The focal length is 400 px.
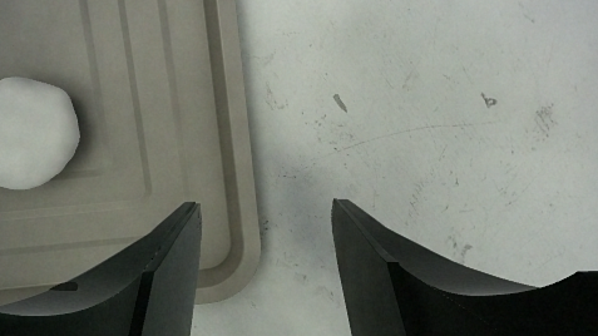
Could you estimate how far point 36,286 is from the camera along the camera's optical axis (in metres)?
0.242

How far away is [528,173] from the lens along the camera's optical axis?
26.4cm

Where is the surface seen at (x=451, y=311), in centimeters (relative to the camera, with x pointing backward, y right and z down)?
(-6.5, 2.5, 2.3)

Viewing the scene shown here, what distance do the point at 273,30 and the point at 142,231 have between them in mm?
147

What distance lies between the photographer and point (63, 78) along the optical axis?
0.746ft

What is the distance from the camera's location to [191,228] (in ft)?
0.416

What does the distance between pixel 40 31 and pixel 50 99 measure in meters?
0.051

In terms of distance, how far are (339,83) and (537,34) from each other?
0.407ft

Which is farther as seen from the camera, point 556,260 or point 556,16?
point 556,260

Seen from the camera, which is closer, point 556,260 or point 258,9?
point 258,9

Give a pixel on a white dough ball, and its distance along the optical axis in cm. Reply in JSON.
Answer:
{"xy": [30, 149], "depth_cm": 19.8}

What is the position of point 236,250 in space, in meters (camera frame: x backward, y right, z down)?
(-0.246, -0.040, 0.051)

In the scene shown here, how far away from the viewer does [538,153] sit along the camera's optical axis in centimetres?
26.3

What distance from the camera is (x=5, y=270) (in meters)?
0.240

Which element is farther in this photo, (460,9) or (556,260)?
(556,260)

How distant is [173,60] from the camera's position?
23.4 centimetres

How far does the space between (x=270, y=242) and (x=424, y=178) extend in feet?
0.349

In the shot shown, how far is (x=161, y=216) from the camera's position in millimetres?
243
